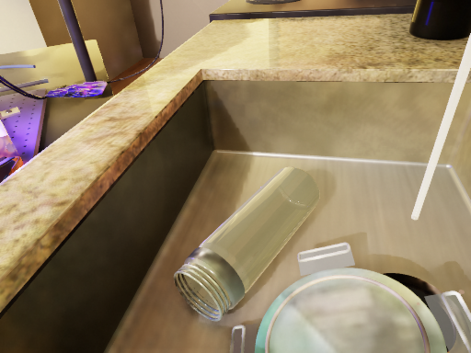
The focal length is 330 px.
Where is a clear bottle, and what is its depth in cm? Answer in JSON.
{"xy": [251, 231], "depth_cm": 33.9}
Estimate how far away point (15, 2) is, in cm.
172.6
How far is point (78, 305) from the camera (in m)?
0.267
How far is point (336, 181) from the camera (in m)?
0.501
